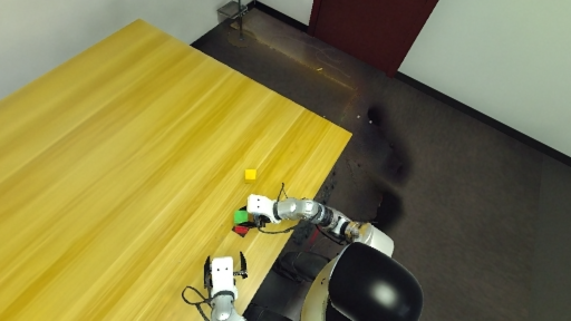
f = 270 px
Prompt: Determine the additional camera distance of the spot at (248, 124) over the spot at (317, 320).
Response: approx. 22.6 inches

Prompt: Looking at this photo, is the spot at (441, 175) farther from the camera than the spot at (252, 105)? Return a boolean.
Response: true

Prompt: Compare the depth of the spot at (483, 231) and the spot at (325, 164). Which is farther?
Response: the spot at (483, 231)

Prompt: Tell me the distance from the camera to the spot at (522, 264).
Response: approx. 69.5 inches

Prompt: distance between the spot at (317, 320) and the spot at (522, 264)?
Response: approx. 76.2 inches

